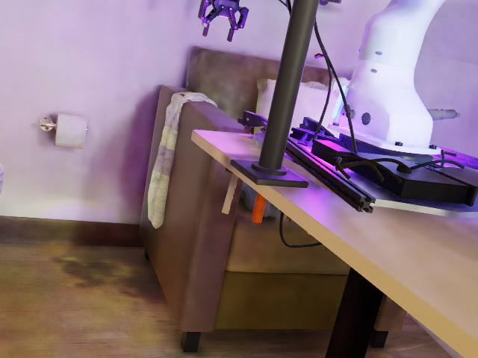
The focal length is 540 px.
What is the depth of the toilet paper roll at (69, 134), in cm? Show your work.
Real size ≈ 11.6 cm
Opposite edges: (68, 147), (72, 115)
Size in the image = √((72 − 68)² + (147 − 115)²) = 32 px
Distance from the camera = focal length × real size / size in the image = 540 × 11.6 / 32 = 195.8 cm
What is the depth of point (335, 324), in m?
1.36
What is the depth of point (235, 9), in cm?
157.6
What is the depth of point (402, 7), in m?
1.02
